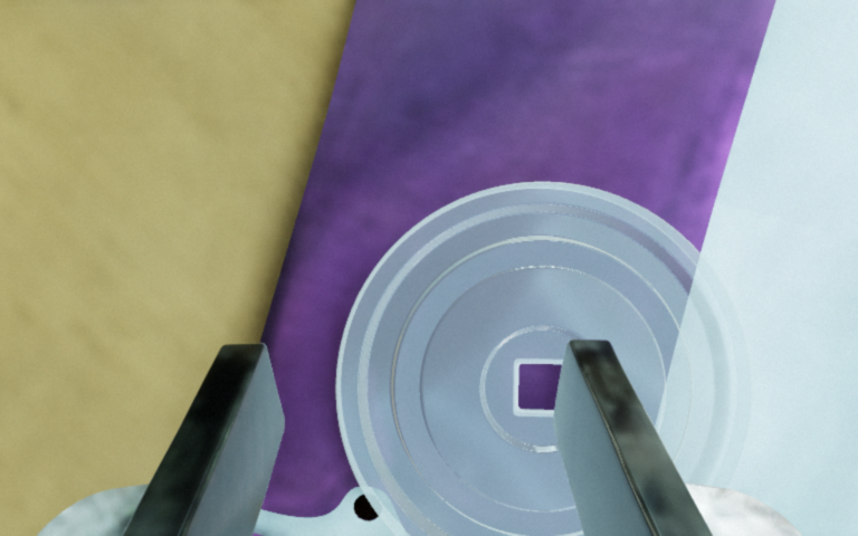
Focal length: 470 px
Q: Given the gripper's current pointing direction, how far ahead of the fingertips is the spot at x=819, y=322? In m, please.
A: 0.028
Q: Given the gripper's current pointing direction, how far ahead of the fingertips is the spot at x=352, y=41? In m, please.
A: 0.068
Q: Given the gripper's current pointing direction, how far ahead of the fingertips is the spot at x=472, y=17? In m, please.
A: 0.071
Q: How far do the fingertips need to slide left or right to match up with the spot at x=352, y=41? In m, please. Count right as positive.
A: -0.018
Q: The spot at x=472, y=17, left of the hand or right of it?
A: right
Q: does the gripper need to shift left to line up with the spot at x=819, y=322
A: No.
